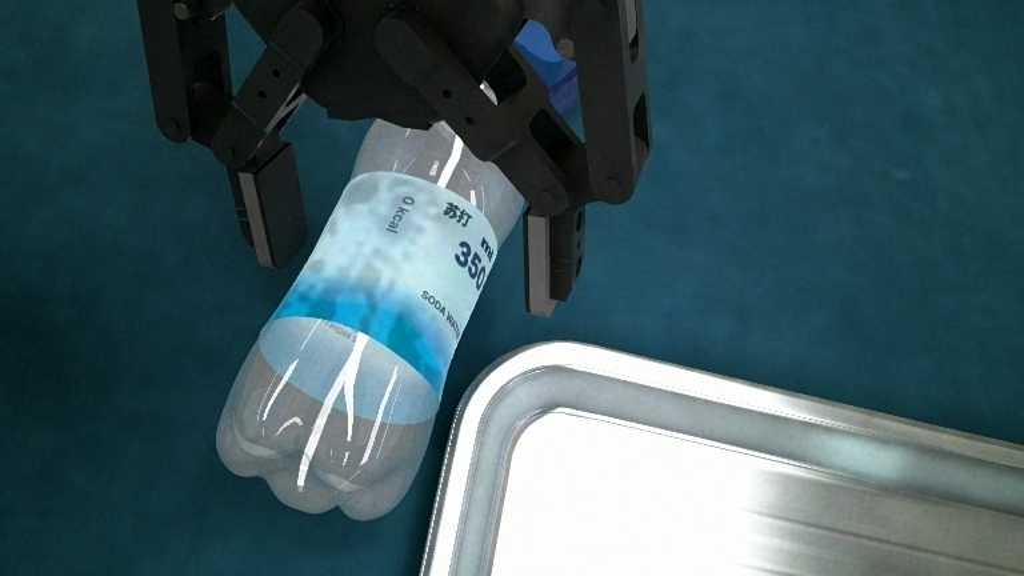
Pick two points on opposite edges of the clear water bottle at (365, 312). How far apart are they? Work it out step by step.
Physical size ≈ 5.3 cm
Edges: (296, 278), (453, 357)
Apparent size = √((453 - 296)² + (357 - 278)²) = 176 px
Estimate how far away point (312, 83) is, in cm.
26.3
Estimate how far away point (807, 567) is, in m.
0.32
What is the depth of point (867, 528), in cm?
32.6
